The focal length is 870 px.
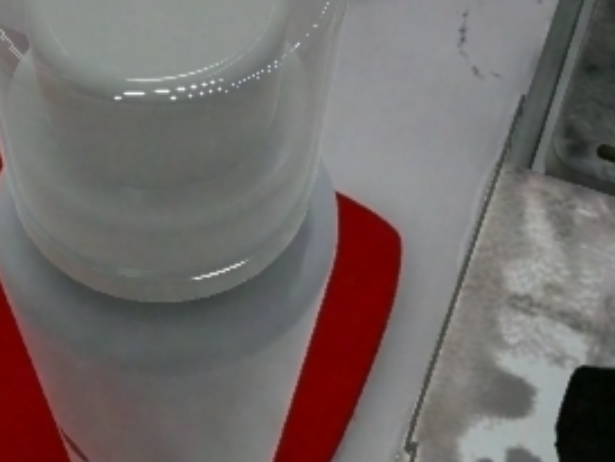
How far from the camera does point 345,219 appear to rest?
0.253m

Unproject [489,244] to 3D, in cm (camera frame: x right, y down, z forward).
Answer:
(5.1, 0.4, 26.0)

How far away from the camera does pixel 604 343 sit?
0.810 ft

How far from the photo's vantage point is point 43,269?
0.095 m

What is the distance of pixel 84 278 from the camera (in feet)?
0.296

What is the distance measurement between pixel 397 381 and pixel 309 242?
0.474 feet

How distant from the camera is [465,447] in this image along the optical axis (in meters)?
0.227

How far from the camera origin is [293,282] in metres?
0.100

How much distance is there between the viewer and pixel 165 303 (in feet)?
0.308

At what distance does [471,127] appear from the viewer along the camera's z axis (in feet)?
0.943

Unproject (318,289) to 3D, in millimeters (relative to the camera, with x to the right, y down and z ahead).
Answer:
(1, 7, 105)

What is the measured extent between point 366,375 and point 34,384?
0.284 feet
